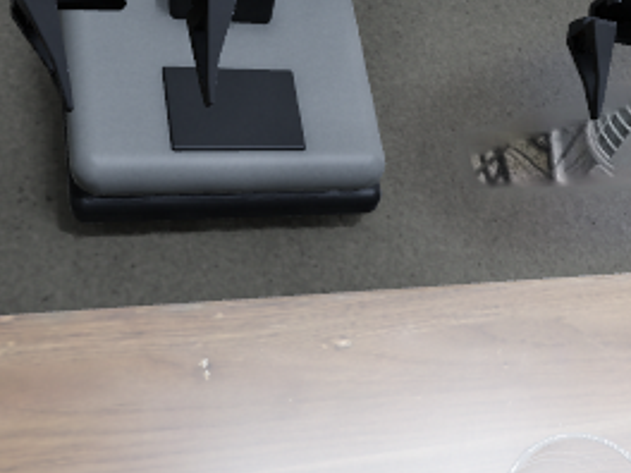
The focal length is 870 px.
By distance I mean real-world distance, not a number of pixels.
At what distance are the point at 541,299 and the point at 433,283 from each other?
0.985m

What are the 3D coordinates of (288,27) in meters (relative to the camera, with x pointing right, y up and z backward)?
(-0.034, 0.346, -1.532)

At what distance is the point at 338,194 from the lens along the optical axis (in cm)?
150.6

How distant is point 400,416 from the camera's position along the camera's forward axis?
549mm

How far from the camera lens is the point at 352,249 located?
5.217ft

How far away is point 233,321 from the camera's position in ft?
1.841

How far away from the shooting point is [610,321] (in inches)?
23.87

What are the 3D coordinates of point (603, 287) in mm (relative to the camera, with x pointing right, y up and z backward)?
(213, -37, -618)

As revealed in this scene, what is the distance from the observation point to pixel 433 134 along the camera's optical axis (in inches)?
68.37

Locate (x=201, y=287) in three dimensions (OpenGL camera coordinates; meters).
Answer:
(-0.176, -0.088, -1.512)

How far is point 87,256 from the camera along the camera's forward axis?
59.27 inches

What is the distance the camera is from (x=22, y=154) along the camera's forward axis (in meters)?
1.570

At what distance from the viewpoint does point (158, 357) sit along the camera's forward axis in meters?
0.544
